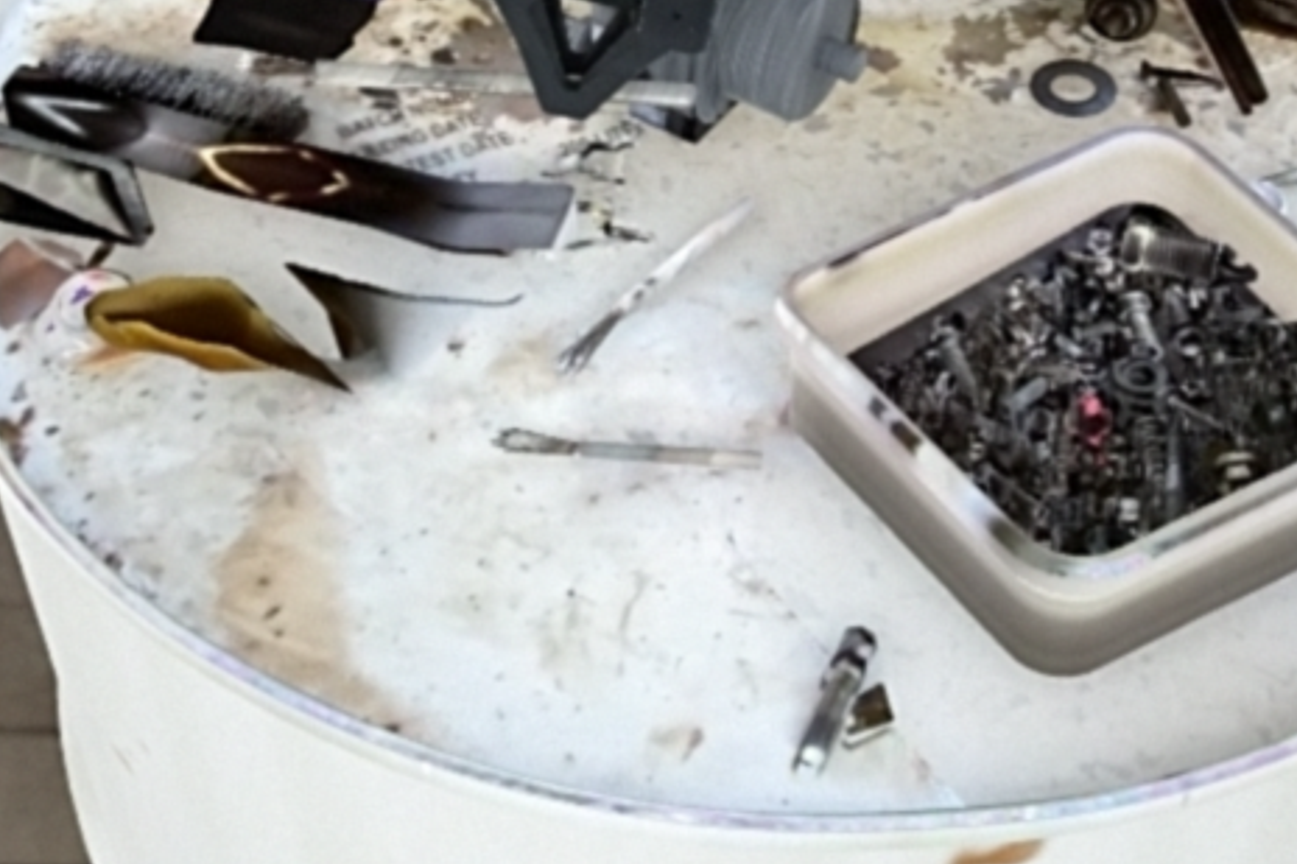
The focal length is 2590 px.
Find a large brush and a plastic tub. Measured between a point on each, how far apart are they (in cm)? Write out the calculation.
Large brush: at (174, 135), depth ≈ 91.2 cm
Plastic tub: at (1139, 605), depth ≈ 71.5 cm
Gap in the image plane ≈ 30.2 cm
Depth gap = 91.2 − 71.5 = 19.7 cm
Total distance = √(gap in the image plane² + depth gap²) = √(30.2² + 19.7²) = 36.1 cm
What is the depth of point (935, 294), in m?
0.814
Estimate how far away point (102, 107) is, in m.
0.927
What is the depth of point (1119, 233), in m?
0.820
